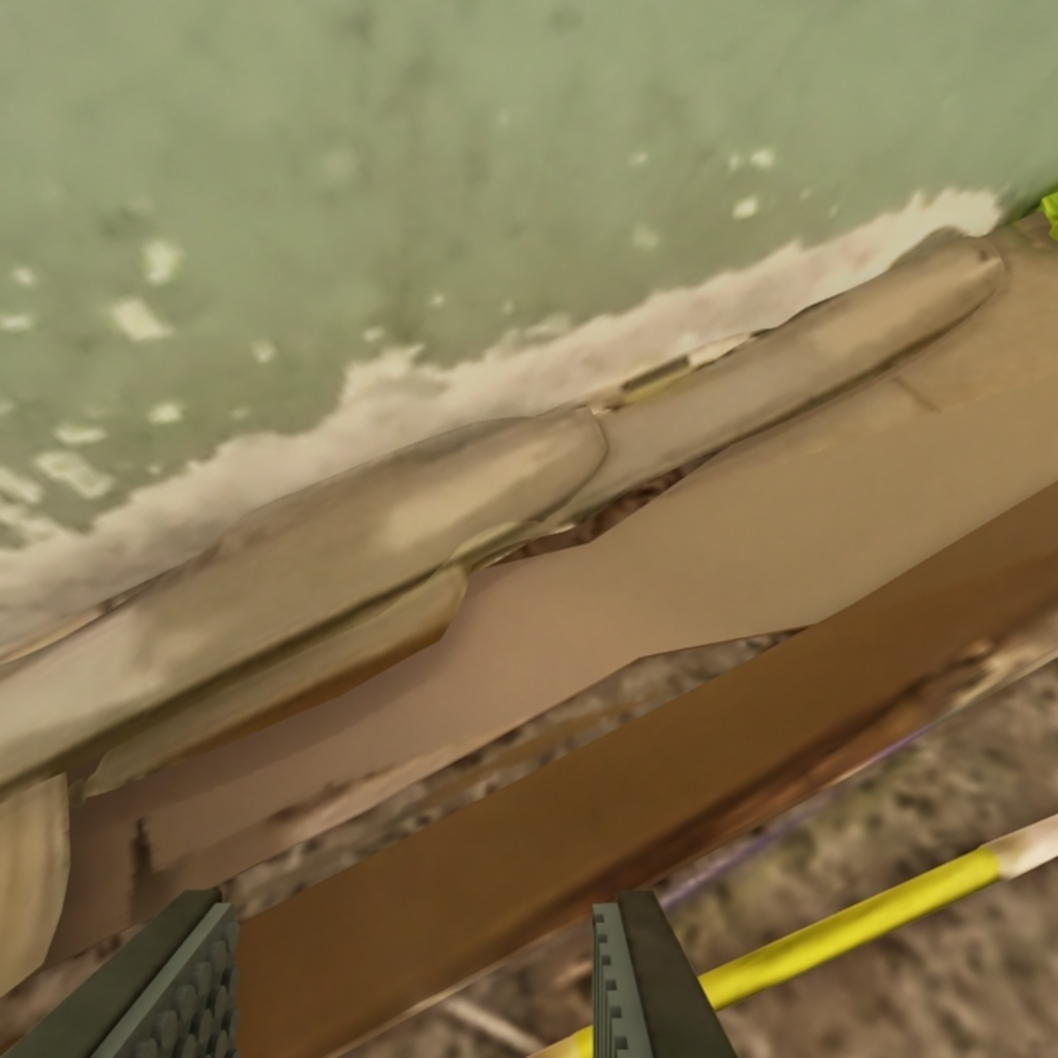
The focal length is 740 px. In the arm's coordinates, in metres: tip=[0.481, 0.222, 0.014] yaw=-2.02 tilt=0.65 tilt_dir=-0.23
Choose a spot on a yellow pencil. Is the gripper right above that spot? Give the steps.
Yellow pencil: pixel (878, 912)
Where the gripper would land: (501, 1010)
Gap right in the picture ≈ 0.066 m
Gap up in the picture ≈ 0.013 m
Picture right, in the arm's axes = (cos(yaw), sin(yaw)) = (cos(-2.02), sin(-2.02)) = (-0.434, -0.901)
Picture up, in the arm's axes = (-sin(yaw), cos(yaw)) = (0.901, -0.434)
Move = gap right · picture right + gap up · picture up = 0.066 · (-0.434, -0.901) + 0.013 · (0.901, -0.434) = (-0.017, -0.065) m
Goal = tip + move = (0.481, 0.222) + (-0.017, -0.065) = (0.464, 0.157) m
Length of the move = √((-0.017)² + (-0.065)²) = 0.067 m
Lined up (within 0.02 m)? 0.067 ≥ 0.02, so no
